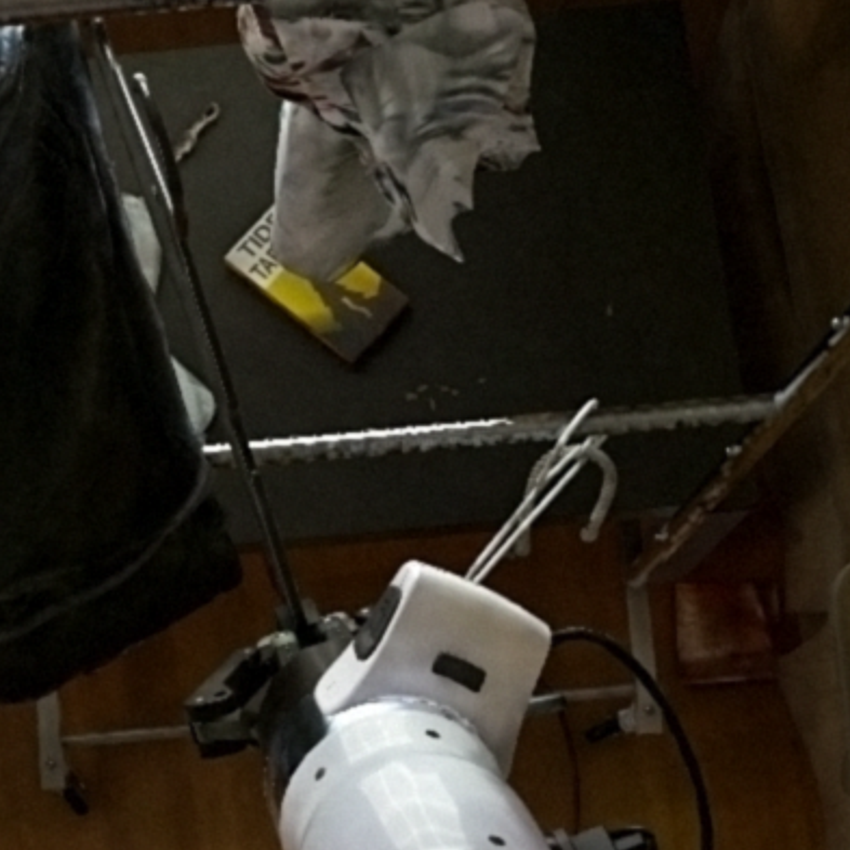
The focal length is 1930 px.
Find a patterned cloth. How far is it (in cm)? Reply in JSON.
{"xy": [383, 135], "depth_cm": 85.1}
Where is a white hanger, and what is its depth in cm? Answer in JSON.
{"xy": [537, 489], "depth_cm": 162.4}
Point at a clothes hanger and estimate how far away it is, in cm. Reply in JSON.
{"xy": [254, 487], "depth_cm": 89.1}
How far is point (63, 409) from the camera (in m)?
1.275
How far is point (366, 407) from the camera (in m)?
2.001
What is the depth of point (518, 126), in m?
1.067
